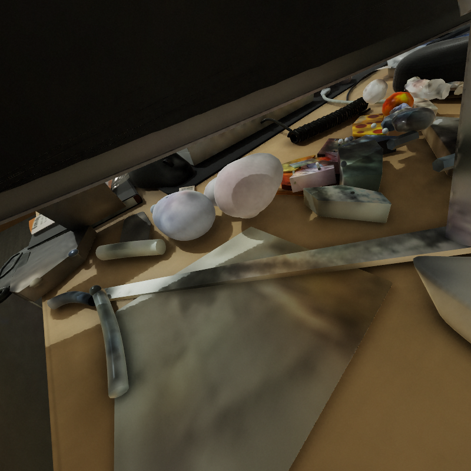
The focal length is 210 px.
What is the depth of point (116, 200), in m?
0.272
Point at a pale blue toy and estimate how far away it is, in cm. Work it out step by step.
Pixel: (191, 222)
Opposite edges: (160, 230), (210, 200)
Size in the image = sqrt((210 - 160)**2 + (230 - 200)**2) = 58 px
True size ~ 5.7 cm
Depth = focal length * true size / size in the image = 210 * 5.7 / 58 = 20.6 cm
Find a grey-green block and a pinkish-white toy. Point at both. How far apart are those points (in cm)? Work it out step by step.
Grey-green block: pixel (318, 201), depth ~ 18.3 cm
Pinkish-white toy: pixel (236, 181), depth ~ 17.4 cm
Offset in the image plane ~ 7.3 cm
Depth offset = 18.3 - 17.4 = 0.9 cm
Distance = sqrt(offset in the image plane**2 + depth offset**2) = sqrt(7.3**2 + 0.9**2) = 7.4 cm
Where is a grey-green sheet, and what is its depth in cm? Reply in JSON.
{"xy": [252, 368], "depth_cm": 11.5}
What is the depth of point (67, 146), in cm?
12.3
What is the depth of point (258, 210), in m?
0.180
